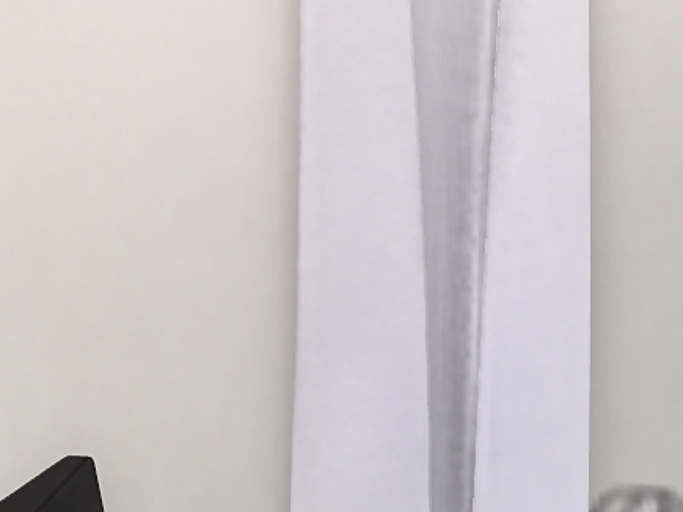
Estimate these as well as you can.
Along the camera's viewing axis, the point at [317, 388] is 151 millimetres out.
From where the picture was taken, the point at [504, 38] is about 143 millimetres away.
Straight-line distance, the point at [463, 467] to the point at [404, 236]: 37 millimetres.
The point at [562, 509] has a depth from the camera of 147 millimetres.
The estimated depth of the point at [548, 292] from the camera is 147 millimetres.
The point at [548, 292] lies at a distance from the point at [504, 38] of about 39 millimetres.
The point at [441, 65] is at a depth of 152 millimetres.
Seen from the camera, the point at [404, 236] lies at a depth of 146 millimetres.
